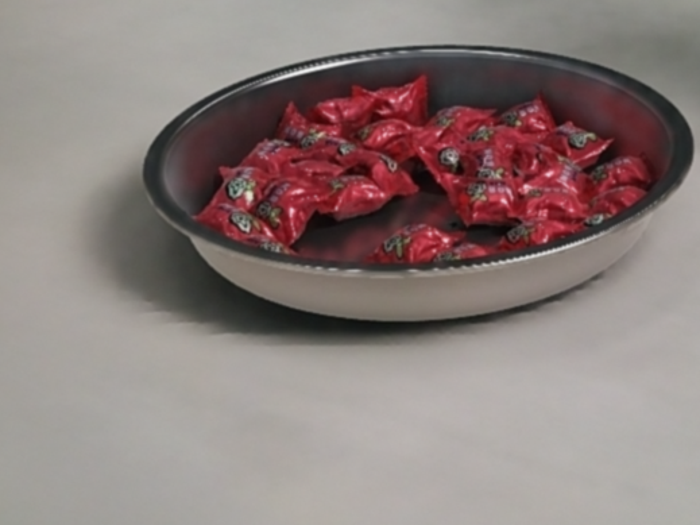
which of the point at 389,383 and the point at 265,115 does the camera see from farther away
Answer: the point at 265,115
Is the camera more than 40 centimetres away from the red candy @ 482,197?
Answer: yes
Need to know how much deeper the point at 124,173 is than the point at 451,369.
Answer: 17.9 centimetres
